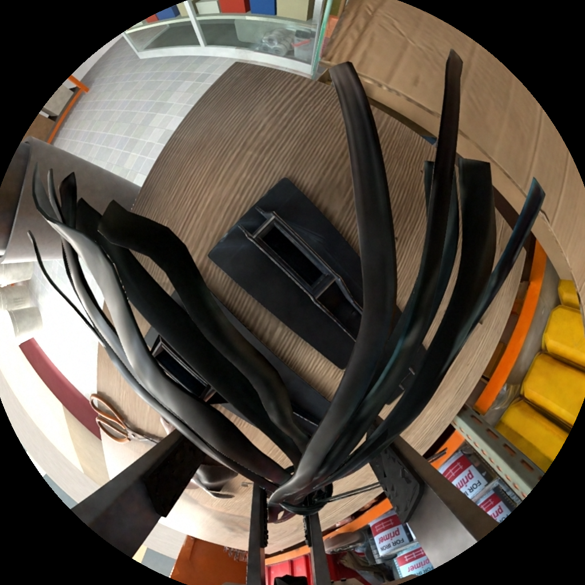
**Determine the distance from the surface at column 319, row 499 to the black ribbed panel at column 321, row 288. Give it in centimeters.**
13.9 cm.

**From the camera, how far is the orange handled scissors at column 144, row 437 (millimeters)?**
241 mm.

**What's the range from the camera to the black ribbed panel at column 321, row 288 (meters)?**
0.158 m.

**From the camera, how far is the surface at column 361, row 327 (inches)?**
1.1 in.

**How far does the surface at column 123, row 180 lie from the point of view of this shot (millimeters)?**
252 mm.

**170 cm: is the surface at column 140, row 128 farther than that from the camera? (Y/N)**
N.

